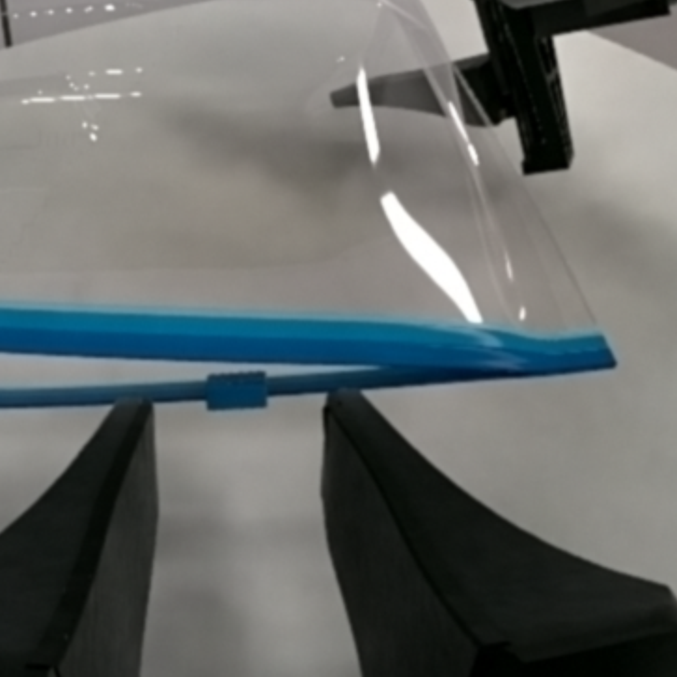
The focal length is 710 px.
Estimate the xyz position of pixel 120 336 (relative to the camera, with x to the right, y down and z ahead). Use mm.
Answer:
(-38, 0, 118)

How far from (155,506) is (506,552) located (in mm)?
63

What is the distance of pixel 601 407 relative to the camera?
198 millimetres

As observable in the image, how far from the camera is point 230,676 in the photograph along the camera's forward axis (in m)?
0.134

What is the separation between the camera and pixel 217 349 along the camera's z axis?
12.1cm

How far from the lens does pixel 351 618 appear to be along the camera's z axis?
0.101m

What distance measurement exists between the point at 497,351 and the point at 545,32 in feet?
0.477

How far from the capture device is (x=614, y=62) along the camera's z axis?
43.0 cm

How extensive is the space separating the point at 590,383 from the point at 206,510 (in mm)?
118

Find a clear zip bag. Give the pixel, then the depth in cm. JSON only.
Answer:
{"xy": [254, 151], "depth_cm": 13.1}

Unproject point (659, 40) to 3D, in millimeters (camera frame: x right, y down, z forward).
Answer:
(350, -308, 657)

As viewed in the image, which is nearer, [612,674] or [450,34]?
[612,674]

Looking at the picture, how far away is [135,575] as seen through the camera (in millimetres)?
91

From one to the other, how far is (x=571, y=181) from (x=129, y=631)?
0.271 metres

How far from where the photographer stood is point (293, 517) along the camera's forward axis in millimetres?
164

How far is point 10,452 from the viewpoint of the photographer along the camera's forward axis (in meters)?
0.168
